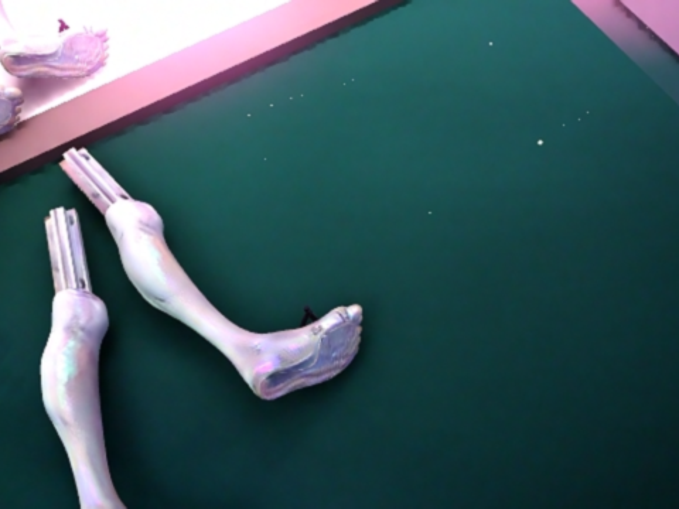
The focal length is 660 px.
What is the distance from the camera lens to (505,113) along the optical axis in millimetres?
453

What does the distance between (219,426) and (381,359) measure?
0.099 meters

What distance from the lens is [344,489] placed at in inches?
13.80

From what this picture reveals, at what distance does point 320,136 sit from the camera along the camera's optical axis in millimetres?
460

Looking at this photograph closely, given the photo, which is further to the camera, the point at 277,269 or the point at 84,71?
the point at 84,71

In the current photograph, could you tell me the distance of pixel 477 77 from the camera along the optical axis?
0.470m

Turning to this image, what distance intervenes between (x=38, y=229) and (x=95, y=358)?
0.122 m

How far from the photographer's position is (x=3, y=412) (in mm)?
390

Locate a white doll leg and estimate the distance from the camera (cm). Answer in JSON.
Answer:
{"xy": [136, 241], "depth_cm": 39.3}

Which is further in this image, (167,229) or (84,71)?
(84,71)

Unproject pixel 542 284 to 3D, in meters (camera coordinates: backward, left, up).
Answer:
(-0.393, -0.119, -0.018)

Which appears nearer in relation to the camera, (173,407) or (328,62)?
(173,407)

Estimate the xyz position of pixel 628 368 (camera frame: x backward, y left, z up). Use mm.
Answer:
(-365, -158, -62)

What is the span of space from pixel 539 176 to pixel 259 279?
0.191 meters

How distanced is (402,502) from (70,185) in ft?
1.017

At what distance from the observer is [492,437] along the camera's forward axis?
1.166 ft

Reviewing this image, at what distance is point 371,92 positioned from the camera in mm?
474

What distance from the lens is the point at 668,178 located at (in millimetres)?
417
